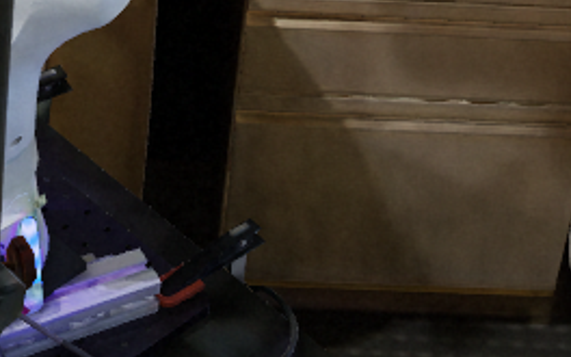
The 3D distance between the cabinet drawer @ [457, 226] and the spot at [187, 314] comes to 0.91 metres.
Relative to the spot at [187, 314], the spot at [215, 42] is further back by 1.11 metres.
The cabinet drawer @ [457, 226] has a depth from the camera of 3.40 metres.
The scene depth at the spot at [65, 109] is 3.02 metres.
